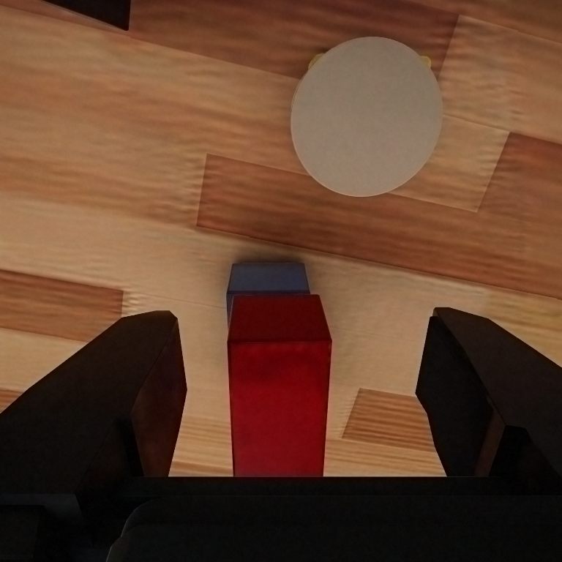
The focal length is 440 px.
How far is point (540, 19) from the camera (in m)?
0.142
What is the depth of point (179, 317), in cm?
18.3
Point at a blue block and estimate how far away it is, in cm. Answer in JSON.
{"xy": [276, 279], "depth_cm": 15.7}
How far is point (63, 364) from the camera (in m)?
0.070
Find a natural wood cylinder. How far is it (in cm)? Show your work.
Pixel: (367, 105)
Edge pixels: (313, 63), (419, 169)
Span in pixels = sqrt((419 - 313)^2 + (169 - 63)^2) = 150 px
True span ≈ 2.9 cm
Depth = focal length * true span / span in pixels = 440 * 2.9 / 150 = 8.5 cm
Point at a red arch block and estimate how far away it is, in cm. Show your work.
Pixel: (274, 442)
Edge pixels: (229, 385), (329, 385)
Span in pixels = 329 - 229 = 100 px
True span ≈ 2.9 cm
Depth = focal length * true span / span in pixels = 440 * 2.9 / 100 = 12.8 cm
